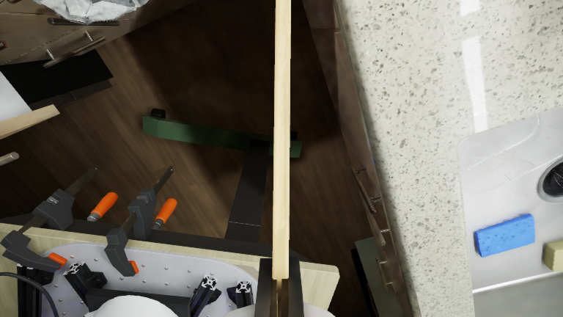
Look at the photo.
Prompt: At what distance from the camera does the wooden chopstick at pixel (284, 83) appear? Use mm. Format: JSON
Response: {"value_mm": 106}

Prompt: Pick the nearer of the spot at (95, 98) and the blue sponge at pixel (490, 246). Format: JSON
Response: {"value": "blue sponge at pixel (490, 246)"}

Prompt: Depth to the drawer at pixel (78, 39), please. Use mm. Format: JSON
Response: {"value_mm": 778}

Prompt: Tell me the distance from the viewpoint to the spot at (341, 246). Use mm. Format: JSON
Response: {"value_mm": 1543}

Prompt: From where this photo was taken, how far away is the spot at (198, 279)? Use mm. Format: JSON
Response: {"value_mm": 485}

